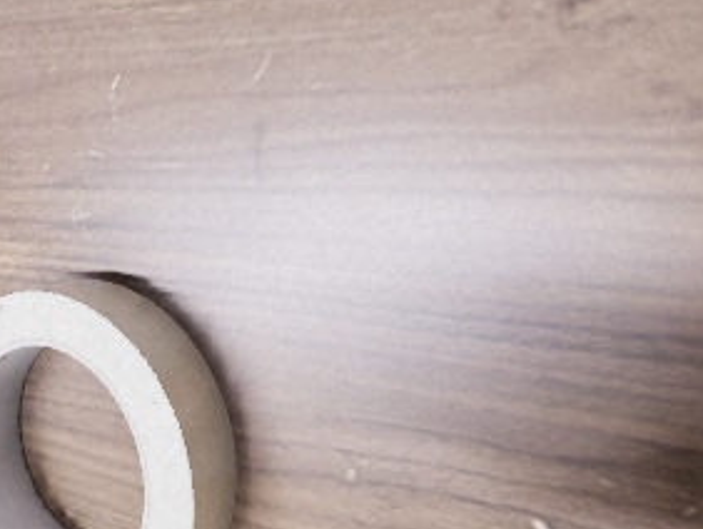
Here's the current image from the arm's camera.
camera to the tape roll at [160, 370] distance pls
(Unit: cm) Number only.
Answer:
19.5
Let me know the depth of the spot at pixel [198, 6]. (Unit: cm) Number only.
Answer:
19.5
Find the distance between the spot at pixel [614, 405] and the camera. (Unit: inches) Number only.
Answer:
6.6
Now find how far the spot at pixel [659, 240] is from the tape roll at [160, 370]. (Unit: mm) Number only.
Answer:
138
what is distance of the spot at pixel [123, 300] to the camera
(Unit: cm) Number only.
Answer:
21.0
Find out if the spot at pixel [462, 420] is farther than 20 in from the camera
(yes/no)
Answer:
No.
